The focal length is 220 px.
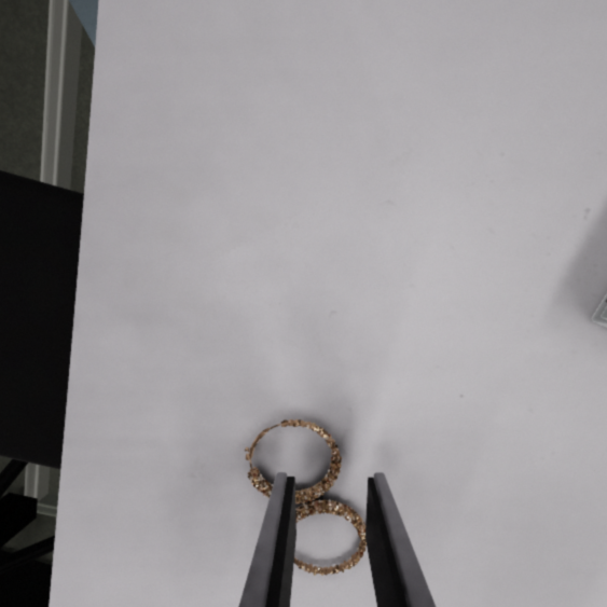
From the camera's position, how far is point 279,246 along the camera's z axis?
97 millimetres

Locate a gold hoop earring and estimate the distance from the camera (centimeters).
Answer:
(316, 492), 10.1 centimeters

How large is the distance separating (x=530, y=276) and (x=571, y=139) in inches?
2.07

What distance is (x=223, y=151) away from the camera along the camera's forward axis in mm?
95

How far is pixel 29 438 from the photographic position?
33.2 centimetres

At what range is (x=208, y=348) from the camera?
0.10 metres

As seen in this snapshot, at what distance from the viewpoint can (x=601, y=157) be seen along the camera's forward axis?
82 millimetres

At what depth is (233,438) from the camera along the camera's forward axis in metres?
0.11

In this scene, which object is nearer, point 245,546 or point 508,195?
point 508,195

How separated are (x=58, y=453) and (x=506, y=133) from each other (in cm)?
56.5

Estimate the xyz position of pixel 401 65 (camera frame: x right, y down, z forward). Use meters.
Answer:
(0.037, -0.087, 0.086)

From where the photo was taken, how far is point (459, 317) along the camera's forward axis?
0.09m

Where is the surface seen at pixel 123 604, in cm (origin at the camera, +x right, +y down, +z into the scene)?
(-10.3, 17.5, 12.4)

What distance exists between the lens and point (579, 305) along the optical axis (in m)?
0.09

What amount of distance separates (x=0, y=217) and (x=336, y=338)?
43.5 cm

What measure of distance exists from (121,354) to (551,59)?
8.24 inches
